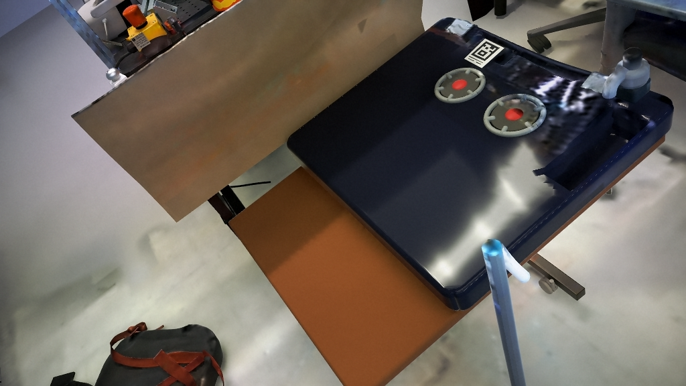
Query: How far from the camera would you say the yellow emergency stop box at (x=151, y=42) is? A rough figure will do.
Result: 4 feet
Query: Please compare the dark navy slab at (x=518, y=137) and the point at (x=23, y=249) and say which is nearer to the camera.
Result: the dark navy slab at (x=518, y=137)
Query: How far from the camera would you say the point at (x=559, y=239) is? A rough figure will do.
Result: 5 feet
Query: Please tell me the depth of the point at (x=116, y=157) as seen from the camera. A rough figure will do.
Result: 3 feet
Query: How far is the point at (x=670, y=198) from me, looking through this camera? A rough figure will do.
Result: 4 feet
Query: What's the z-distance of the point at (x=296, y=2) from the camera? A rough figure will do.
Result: 3 feet
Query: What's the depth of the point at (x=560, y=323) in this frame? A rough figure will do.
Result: 4 feet
